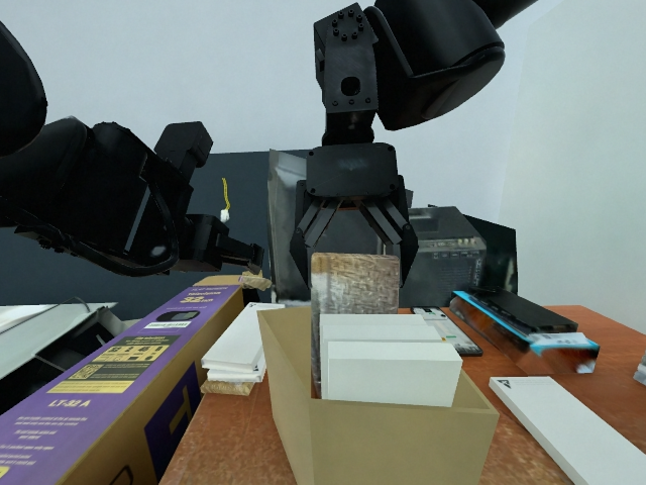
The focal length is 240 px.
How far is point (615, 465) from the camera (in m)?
0.238
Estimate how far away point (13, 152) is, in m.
0.111
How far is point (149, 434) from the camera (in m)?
0.298
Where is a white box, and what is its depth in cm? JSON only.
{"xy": [422, 383], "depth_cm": 15.8}
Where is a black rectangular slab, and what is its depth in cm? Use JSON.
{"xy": [511, 309], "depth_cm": 43.0}
